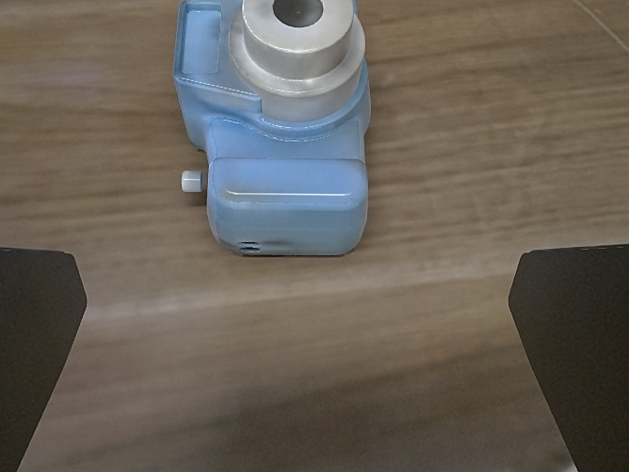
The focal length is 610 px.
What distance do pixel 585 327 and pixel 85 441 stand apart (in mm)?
125

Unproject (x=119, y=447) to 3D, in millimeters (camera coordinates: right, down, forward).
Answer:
(-49, 53, 153)

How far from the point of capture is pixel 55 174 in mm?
181

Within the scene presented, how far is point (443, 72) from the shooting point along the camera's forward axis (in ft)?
0.669

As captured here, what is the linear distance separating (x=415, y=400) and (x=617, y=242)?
0.078 m

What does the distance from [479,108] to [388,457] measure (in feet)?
0.368

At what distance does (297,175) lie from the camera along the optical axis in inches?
5.93

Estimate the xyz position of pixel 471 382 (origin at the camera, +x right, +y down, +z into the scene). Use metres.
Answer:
(0.042, 0.039, 0.164)

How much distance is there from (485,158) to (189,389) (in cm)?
11.2

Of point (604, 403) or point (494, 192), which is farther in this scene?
point (494, 192)

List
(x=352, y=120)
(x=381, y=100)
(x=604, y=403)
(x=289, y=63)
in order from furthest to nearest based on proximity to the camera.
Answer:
(x=381, y=100) > (x=352, y=120) > (x=289, y=63) > (x=604, y=403)

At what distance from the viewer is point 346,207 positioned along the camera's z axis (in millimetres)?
150

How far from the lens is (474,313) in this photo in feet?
0.564

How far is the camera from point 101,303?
0.167 m

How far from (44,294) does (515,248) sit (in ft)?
0.443

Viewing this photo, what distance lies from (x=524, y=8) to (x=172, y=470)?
188mm

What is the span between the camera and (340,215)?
0.153 metres

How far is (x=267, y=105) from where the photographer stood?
0.514 ft

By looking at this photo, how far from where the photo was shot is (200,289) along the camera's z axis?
6.69 inches

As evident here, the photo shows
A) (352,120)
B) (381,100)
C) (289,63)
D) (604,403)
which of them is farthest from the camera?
(381,100)

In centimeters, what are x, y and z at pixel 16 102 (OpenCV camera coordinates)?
(-9.4, -4.2, 19.0)

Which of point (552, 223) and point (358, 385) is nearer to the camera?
point (358, 385)

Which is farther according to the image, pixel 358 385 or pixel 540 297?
pixel 358 385
